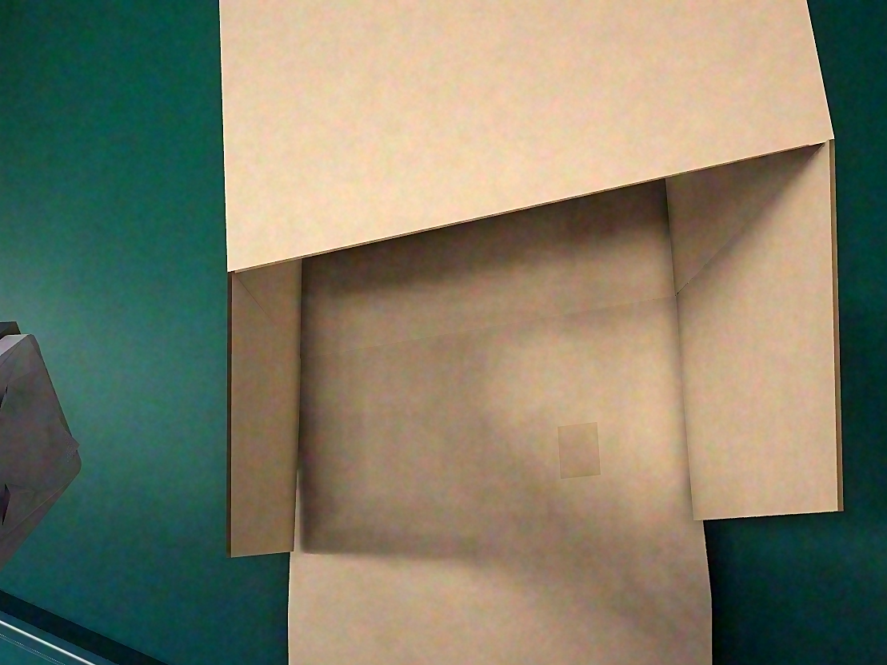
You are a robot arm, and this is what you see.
end effector tip to the cream cardboard box @ (553,419) distance: 1.6 inches
the spot at pixel (357,114) sideways correction: 0.6 inches left
tool tip to the spot at pixel (657,404): 1.6 inches
depth of the spot at pixel (877,200): 4.1 inches
the spot at pixel (357,114) forward distance from tips along the gripper's axis: 1.0 inches
jaw alignment to the spot at pixel (877,200): 2.1 inches right, then 0.3 inches up
Cam-frame end effector up/down to face the spot at pixel (357,114): Up
